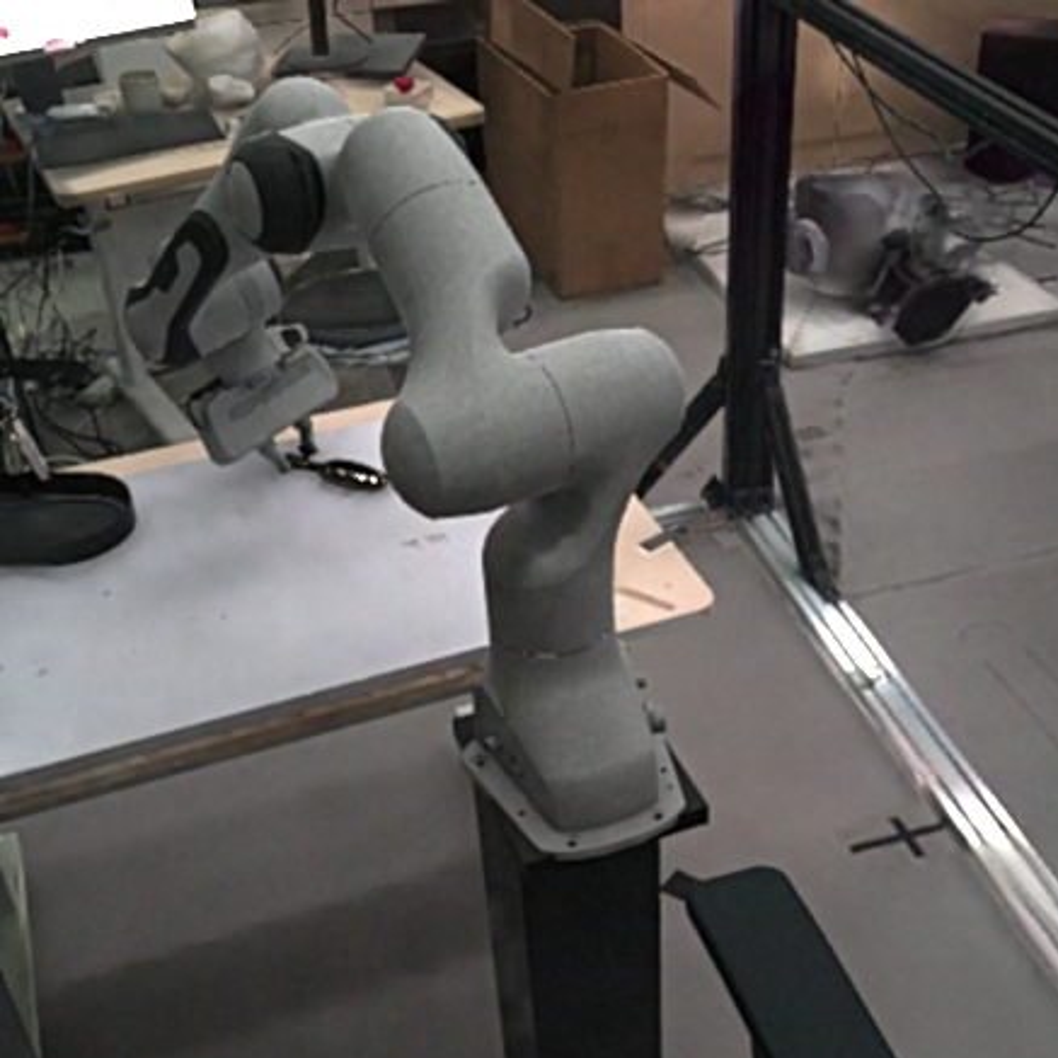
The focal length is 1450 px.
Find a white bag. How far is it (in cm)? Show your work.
Location: (228, 37)
Edge pixels: (179, 65), (258, 41)
Apparent size = sqrt((258 - 179)**2 + (65 - 41)**2) = 83 px
Actual size ~ 16.5 cm
Depth = focal length * actual size / apparent size = 1450 * 16.5 / 83 = 288.3 cm
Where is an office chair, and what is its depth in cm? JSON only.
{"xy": [795, 979], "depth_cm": 107.7}
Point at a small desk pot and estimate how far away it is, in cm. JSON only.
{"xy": [134, 85], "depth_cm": 283.7}
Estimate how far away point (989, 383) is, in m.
3.228
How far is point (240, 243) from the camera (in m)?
1.416
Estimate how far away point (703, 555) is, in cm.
271.6
